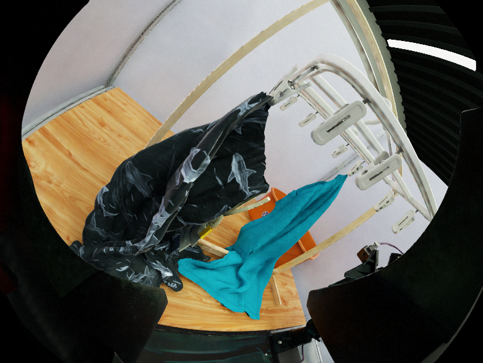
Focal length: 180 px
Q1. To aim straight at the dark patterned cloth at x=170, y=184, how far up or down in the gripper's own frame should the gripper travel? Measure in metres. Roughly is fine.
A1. Up: 0.05 meters.

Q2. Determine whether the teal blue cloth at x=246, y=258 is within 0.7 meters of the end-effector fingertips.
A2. Yes.

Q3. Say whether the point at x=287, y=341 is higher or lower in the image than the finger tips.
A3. Lower.

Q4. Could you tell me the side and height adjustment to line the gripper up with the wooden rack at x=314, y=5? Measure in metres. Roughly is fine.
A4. Right: 0.10 meters; up: 0.30 meters.

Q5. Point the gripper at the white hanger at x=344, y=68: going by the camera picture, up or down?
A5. Up.

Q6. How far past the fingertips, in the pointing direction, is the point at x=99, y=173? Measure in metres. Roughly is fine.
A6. 0.24 meters.

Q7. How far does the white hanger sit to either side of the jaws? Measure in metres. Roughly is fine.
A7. Right: 0.09 meters.

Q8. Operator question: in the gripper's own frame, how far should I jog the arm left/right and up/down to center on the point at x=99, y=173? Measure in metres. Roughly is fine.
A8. Left: 0.32 meters; up: 0.06 meters.

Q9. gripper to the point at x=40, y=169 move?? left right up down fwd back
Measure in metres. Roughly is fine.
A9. Left: 0.39 meters; up: 0.08 meters; forward: 0.11 meters.

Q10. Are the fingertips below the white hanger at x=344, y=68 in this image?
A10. Yes.

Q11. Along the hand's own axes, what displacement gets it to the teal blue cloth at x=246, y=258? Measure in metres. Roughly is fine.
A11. Right: 0.02 meters; down: 0.19 meters; forward: 0.38 meters.

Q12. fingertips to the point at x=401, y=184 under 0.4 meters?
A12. Yes.

